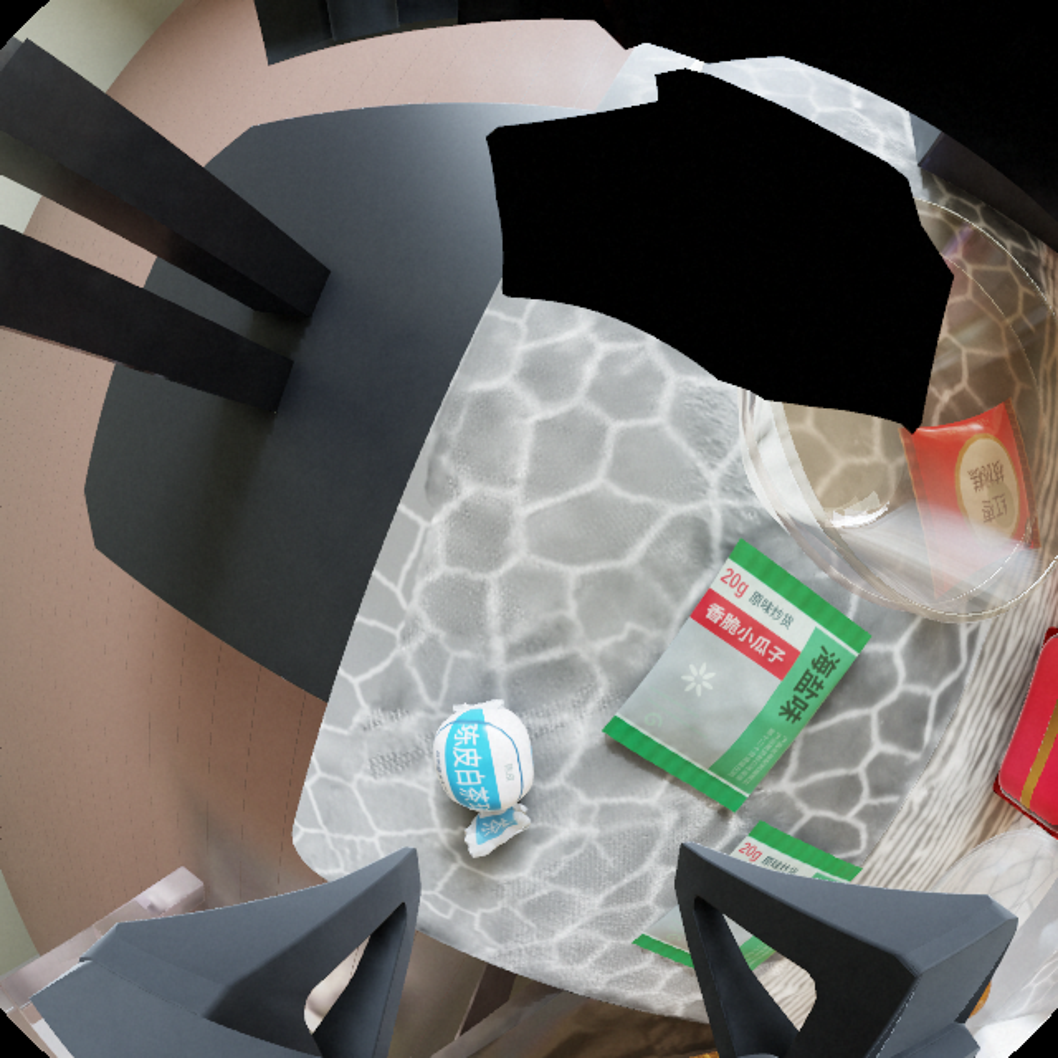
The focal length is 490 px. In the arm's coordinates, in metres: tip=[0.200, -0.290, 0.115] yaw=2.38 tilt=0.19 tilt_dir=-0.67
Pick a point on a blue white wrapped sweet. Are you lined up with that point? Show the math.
Blue white wrapped sweet: at (486, 746)
Spot straight below the gripper: (579, 746)
Offset right in the picture: about -0.027 m
Offset up in the picture: about 0.010 m
Picture right, in the arm's axes = (cos(yaw), sin(yaw)) = (cos(2.38), sin(2.38)) = (-0.724, 0.690)
Picture up, in the arm's axes = (-sin(yaw), cos(yaw)) = (-0.690, -0.724)
Move = offset right * picture right + offset up * picture up = -0.027 * (-0.724, 0.690) + 0.010 * (-0.690, -0.724) = (0.013, -0.026) m
Goal = tip + move = (0.200, -0.290) + (0.013, -0.026) = (0.213, -0.316) m
Distance to move = sqrt(0.013^2 + (-0.026)^2) = 0.029 m
Lined up (within 0.02 m)? 0.029 >= 0.02, so no
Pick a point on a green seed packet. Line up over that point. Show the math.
Green seed packet: at (756, 668)
Spot straight below the gripper: (579, 746)
Offset right in the picture: about 0.062 m
Offset up in the picture: about 0.031 m
Picture right, in the arm's axes = (cos(yaw), sin(yaw)) = (cos(2.38), sin(2.38)) = (-0.724, 0.690)
Picture up, in the arm's axes = (-sin(yaw), cos(yaw)) = (-0.690, -0.724)
Move = offset right * picture right + offset up * picture up = 0.062 * (-0.724, 0.690) + 0.031 * (-0.690, -0.724) = (-0.066, 0.020) m
Goal = tip + move = (0.200, -0.290) + (-0.066, 0.020) = (0.134, -0.270) m
Distance to move = sqrt((-0.066)^2 + 0.020^2) = 0.069 m
Already lined up (within 0.02 m)? 0.069 >= 0.02, so no
